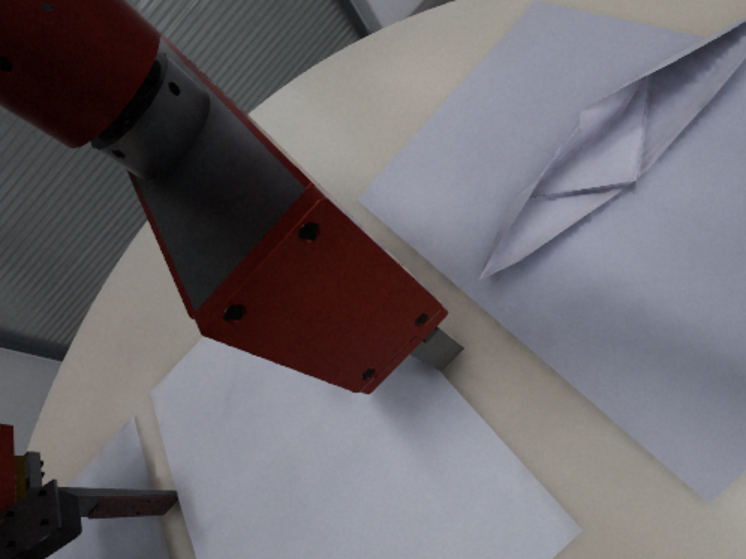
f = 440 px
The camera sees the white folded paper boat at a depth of 255 millimeters.
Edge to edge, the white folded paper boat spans 46 millimeters.
